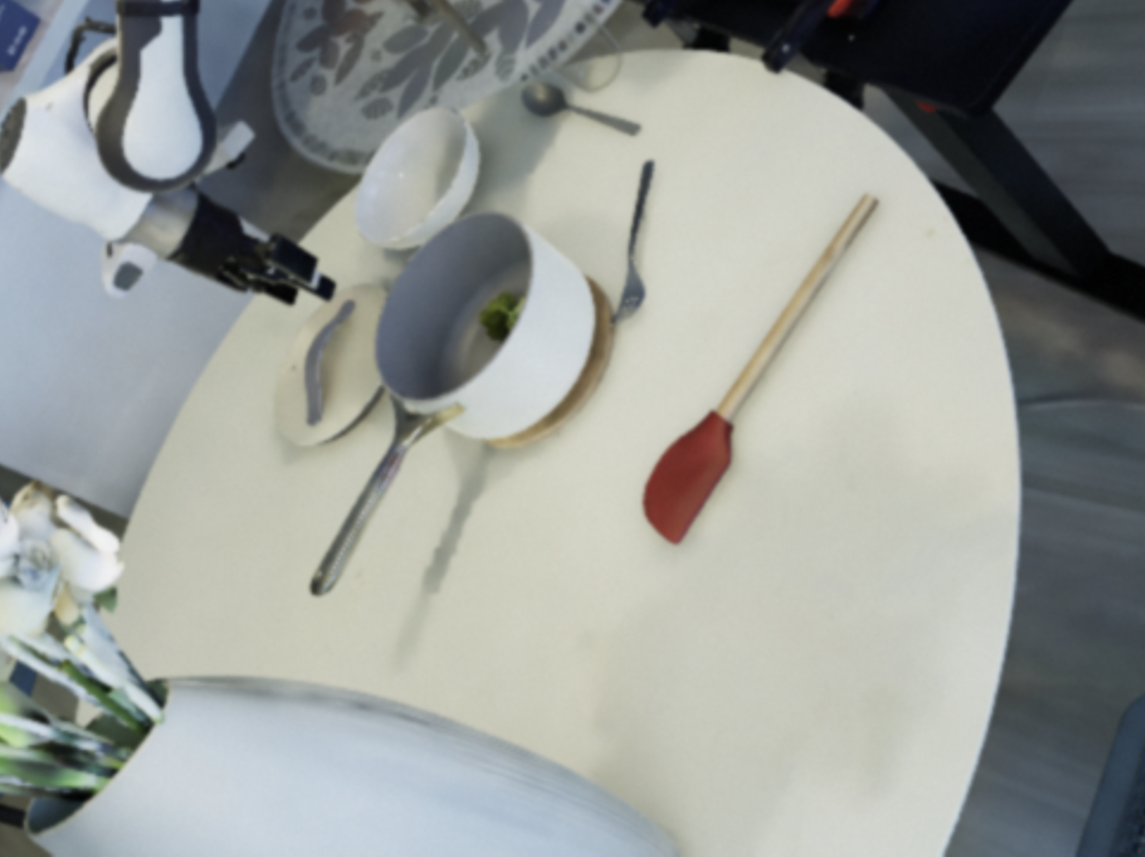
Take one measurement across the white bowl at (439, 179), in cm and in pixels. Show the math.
Real size ≈ 18.0 cm
Edge pixels: (362, 236), (470, 127)
Size in the image = √((470 - 362)² + (236 - 127)²) = 153 px
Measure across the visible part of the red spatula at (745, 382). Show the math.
Real size ≈ 32.4 cm
Edge pixels: (652, 528), (867, 192)
Size in the image = √((867 - 652)² + (528 - 192)²) = 399 px
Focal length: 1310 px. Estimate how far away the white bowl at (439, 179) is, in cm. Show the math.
Distance from the camera = focal length × real size / size in the image = 1310 × 18.0 / 153 = 154.1 cm
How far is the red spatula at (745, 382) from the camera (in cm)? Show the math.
Distance from the camera = focal length × real size / size in the image = 1310 × 32.4 / 399 = 106.4 cm
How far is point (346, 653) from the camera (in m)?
1.27
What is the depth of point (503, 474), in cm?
123.1
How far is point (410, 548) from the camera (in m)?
1.27
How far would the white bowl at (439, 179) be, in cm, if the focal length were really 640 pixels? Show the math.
Distance from the camera = focal length × real size / size in the image = 640 × 18.0 / 153 = 75.3 cm
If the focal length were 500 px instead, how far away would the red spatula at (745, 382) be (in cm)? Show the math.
Distance from the camera = focal length × real size / size in the image = 500 × 32.4 / 399 = 40.6 cm
